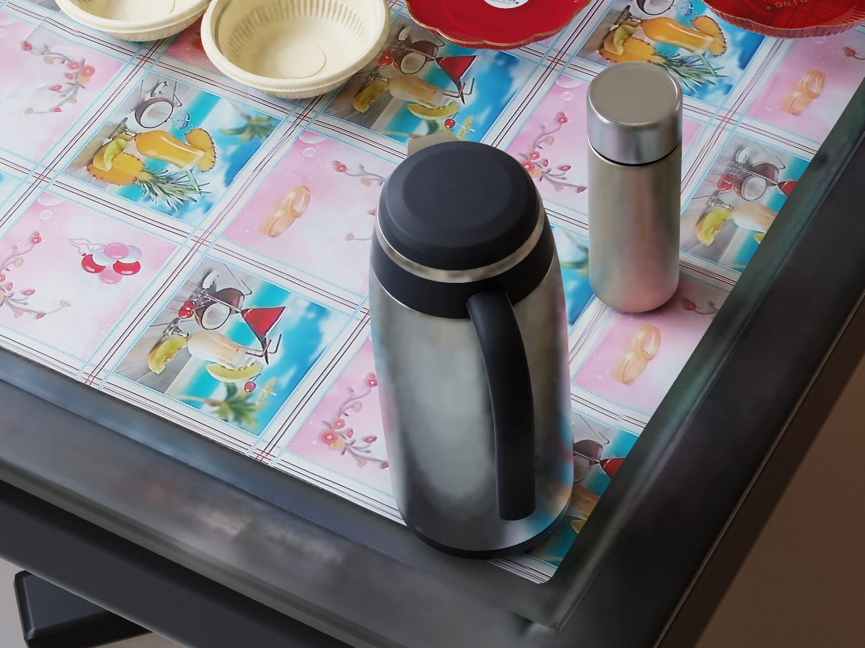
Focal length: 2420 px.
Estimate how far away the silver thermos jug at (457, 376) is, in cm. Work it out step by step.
Real size ≈ 12.4 cm
Opposite edges: (377, 384), (569, 367)
Size in pixels = √((569 − 377)² + (384 − 367)²) = 193 px
Depth = focal length × real size ÷ size in pixels = 2420 × 12.4 ÷ 193 = 155.5 cm
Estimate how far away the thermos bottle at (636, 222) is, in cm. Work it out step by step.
Real size ≈ 6.6 cm
Opposite edges: (588, 221), (679, 223)
Size in pixels = √((679 − 588)² + (223 − 221)²) = 91 px
Depth = focal length × real size ÷ size in pixels = 2420 × 6.6 ÷ 91 = 175.5 cm
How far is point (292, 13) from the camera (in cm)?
200.4
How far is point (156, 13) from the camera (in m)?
2.021
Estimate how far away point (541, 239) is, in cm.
146.5
